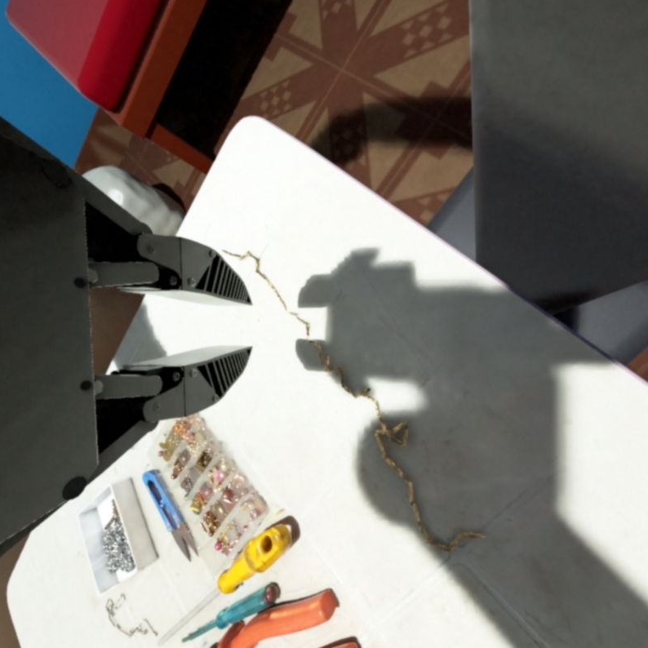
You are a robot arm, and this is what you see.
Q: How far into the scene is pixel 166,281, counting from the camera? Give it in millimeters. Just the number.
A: 128
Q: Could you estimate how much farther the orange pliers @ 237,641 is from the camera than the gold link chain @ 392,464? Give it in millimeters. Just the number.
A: 40
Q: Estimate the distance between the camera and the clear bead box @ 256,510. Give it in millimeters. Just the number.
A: 245
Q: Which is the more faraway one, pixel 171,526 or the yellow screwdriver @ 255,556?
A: pixel 171,526
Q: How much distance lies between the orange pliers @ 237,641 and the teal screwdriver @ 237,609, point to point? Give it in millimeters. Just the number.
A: 20
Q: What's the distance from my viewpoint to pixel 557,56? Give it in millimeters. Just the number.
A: 109
